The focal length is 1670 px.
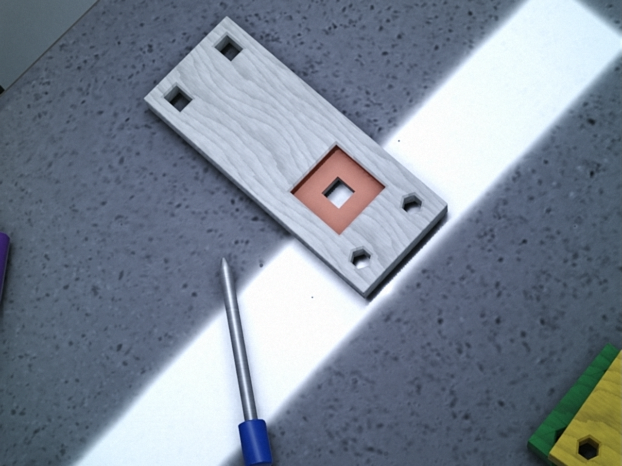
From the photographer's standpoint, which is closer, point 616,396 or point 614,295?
point 616,396

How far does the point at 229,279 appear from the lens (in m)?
0.752

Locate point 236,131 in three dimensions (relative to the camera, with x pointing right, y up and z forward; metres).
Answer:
(-0.034, 0.047, 0.768)

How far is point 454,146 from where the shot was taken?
0.769 m

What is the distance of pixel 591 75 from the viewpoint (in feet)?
2.538

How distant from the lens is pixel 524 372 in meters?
0.735

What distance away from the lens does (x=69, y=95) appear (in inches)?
31.21

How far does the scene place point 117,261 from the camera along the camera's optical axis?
0.766 m

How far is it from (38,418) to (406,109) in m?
0.220

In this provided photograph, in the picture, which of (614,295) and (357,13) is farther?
(357,13)

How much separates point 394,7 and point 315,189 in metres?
0.100

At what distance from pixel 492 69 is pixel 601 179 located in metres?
0.073

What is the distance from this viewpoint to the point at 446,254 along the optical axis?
0.754 meters

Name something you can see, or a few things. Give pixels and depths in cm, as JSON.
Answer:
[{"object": "metal rod", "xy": [258, 454], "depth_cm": 72.1}, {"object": "white slab", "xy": [256, 99], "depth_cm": 77.2}]

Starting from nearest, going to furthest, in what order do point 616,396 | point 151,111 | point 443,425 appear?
point 616,396 < point 443,425 < point 151,111

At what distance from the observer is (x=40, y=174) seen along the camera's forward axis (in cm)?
78.2

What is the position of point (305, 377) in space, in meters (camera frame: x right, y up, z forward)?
(-0.002, -0.065, 0.742)

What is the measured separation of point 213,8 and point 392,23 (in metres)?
0.087
